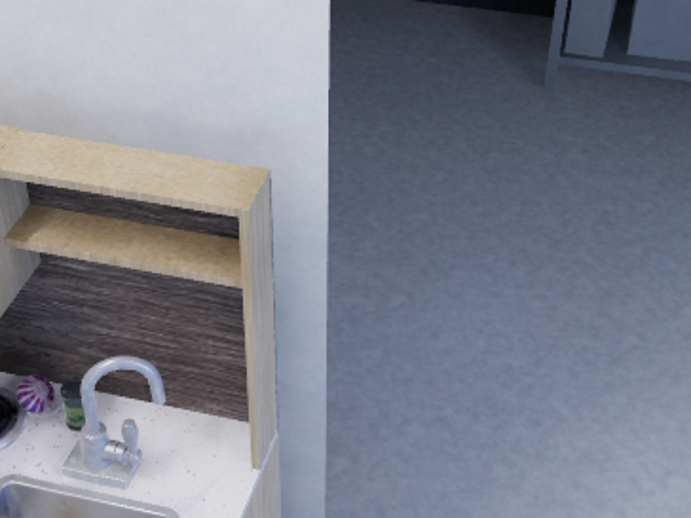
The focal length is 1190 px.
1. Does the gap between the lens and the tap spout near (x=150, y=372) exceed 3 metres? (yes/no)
No
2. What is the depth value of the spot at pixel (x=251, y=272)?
About 1.37 metres.
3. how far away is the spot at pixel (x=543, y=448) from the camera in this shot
Approximately 2.43 metres.
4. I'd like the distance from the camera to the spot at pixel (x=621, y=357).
Roughly 2.65 metres from the viewpoint.
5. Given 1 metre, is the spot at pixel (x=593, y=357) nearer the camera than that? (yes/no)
No
